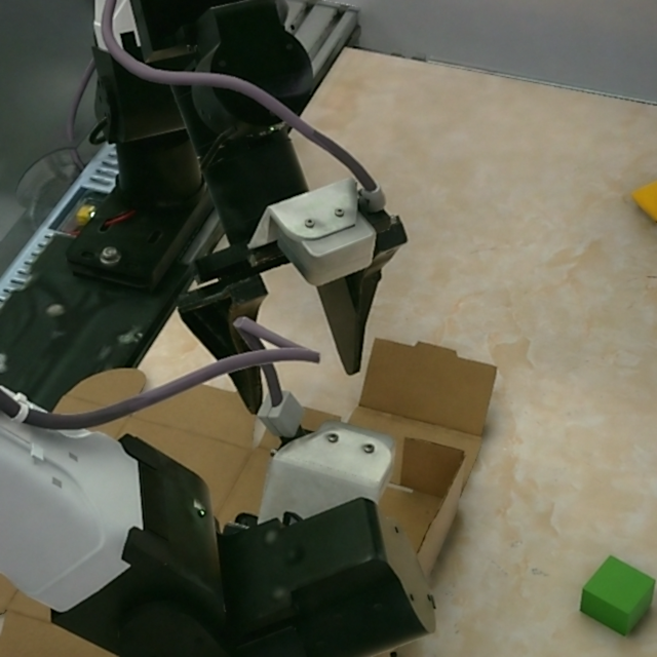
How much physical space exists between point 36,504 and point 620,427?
0.55 m

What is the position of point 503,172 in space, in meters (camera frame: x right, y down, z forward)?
(0.138, -0.122, 1.297)

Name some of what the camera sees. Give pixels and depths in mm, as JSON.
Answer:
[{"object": "small green cube", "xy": [624, 605], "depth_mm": 959}]

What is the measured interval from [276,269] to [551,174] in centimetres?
24.0

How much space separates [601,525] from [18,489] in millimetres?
495

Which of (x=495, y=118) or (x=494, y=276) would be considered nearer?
(x=494, y=276)

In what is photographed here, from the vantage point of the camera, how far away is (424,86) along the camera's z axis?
4.544 ft

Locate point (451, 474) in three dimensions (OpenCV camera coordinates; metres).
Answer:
(0.077, 0.091, 1.031)

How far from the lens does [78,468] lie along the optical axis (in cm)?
66.4

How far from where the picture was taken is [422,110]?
1361 mm

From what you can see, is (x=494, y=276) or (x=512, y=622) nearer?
(x=512, y=622)

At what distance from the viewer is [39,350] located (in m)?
1.16

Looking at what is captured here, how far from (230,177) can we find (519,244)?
0.34 m

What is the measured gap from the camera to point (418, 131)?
52.72 inches

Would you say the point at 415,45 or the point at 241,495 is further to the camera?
the point at 415,45

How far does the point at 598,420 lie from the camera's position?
3.610 ft

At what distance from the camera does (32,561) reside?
663 mm

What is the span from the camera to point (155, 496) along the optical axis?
69.5 centimetres
